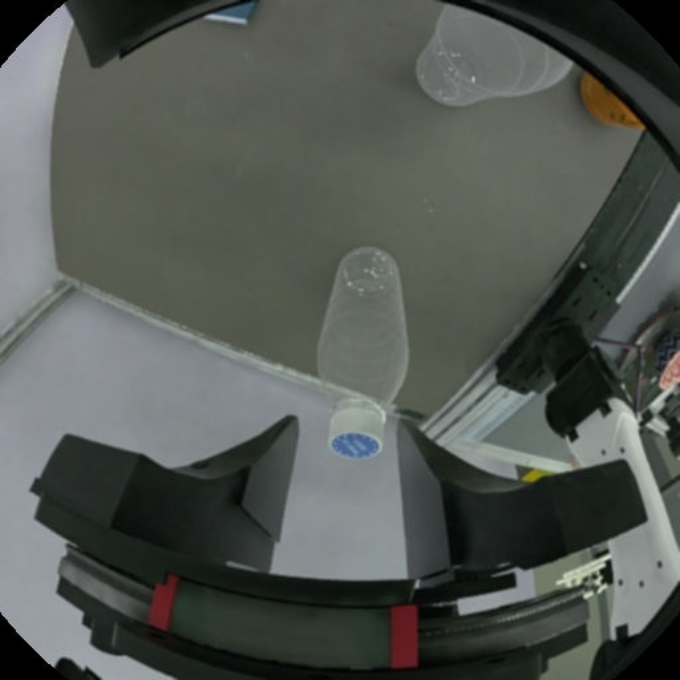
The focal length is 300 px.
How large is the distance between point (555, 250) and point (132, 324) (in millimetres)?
654

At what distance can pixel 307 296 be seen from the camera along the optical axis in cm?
35.4

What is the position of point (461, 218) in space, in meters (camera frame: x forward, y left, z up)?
(0.273, -0.124, 0.124)

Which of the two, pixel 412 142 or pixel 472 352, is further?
pixel 472 352

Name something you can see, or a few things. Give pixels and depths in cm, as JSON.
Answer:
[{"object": "bottle cap", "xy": [360, 430], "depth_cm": 14.8}, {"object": "clear bottle", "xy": [372, 318], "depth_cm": 19.5}]

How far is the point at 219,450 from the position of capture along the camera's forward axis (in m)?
0.376

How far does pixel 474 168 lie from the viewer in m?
0.238

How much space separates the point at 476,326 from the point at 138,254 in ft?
1.500

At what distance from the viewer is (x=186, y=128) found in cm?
23.3

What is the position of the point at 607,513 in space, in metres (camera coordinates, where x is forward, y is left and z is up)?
(0.025, -0.038, -0.025)

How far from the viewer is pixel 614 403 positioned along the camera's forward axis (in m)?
0.175

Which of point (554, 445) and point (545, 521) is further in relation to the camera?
point (554, 445)

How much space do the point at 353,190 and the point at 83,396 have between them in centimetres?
46.0

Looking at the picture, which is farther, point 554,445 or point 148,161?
point 554,445

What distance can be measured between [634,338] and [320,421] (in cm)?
54.9

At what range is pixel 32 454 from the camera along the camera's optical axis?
0.227 meters

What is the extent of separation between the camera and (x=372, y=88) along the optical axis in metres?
0.204

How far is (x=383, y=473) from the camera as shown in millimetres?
452
